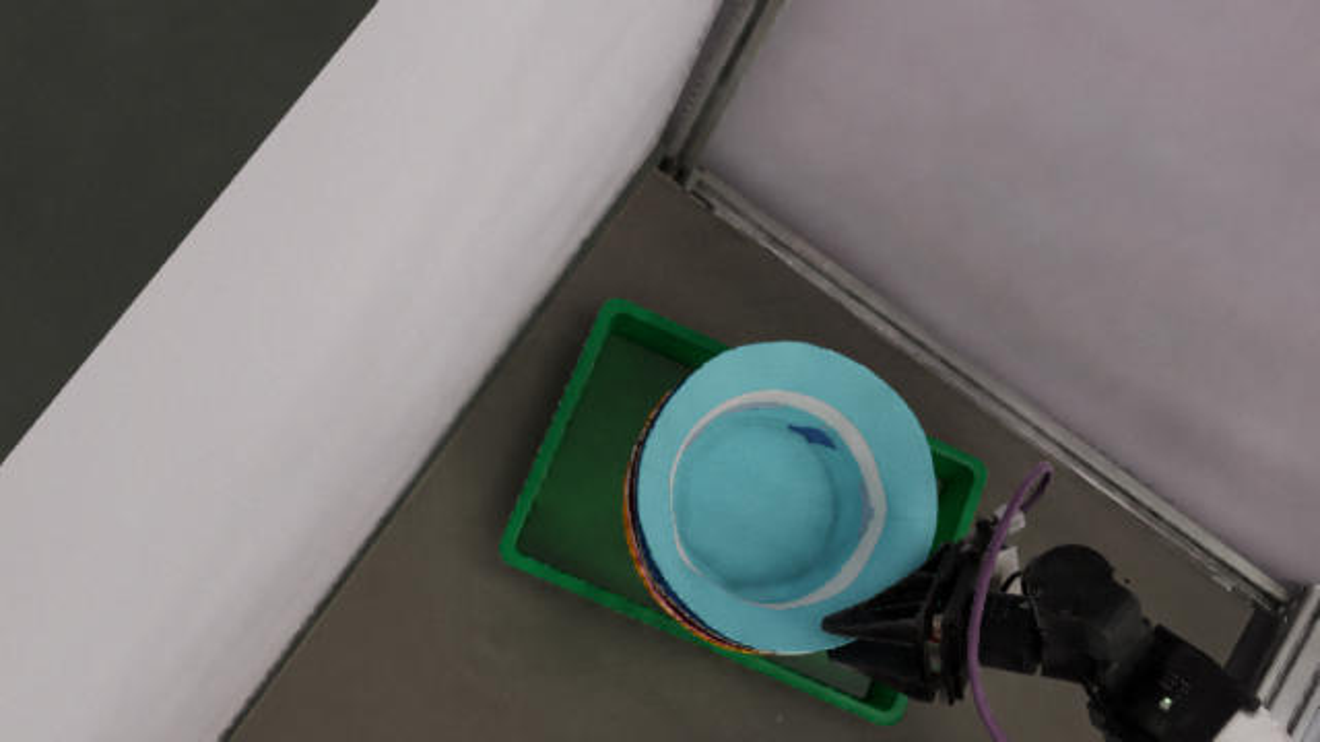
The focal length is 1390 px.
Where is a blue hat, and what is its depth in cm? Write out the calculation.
Pixel: (708, 499)
Edge pixels: (685, 603), (884, 382)
Apparent span = sqrt((884 - 685)^2 + (603 - 382)^2) = 297 px
Real span: about 23.6 cm
Depth = focal length * real span / apparent span = 1390 * 23.6 / 297 = 110.5 cm
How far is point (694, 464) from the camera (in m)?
1.178
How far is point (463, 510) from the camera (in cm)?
122.6
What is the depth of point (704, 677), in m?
1.233
